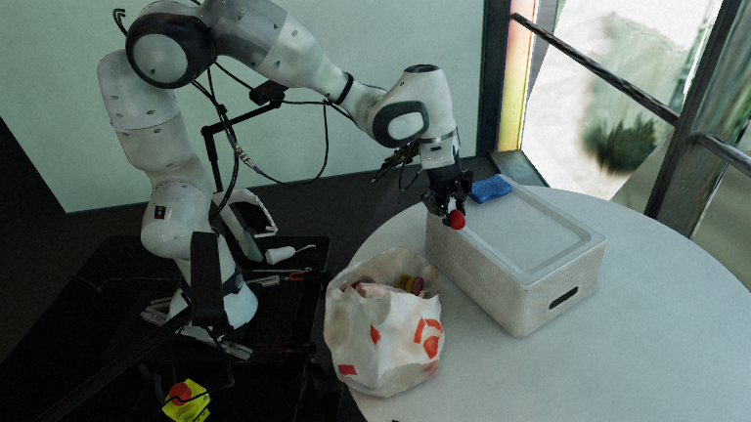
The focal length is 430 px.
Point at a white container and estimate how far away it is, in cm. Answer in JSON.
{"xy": [519, 260], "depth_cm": 96.2}
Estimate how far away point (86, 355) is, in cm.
104.1
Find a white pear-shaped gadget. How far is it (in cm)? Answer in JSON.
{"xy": [287, 253], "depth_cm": 123.0}
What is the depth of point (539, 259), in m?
0.959
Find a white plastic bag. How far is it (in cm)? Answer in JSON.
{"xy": [397, 353], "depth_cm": 84.0}
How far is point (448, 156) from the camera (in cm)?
81.0
